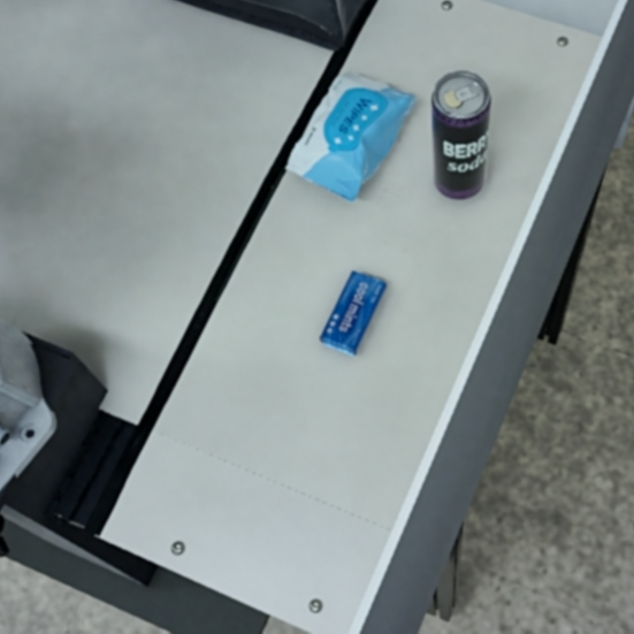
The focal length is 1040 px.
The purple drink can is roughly 5.5 centimetres across.
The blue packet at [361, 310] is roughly 3.9 centimetres across.
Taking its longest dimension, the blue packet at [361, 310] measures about 8.0 centimetres.
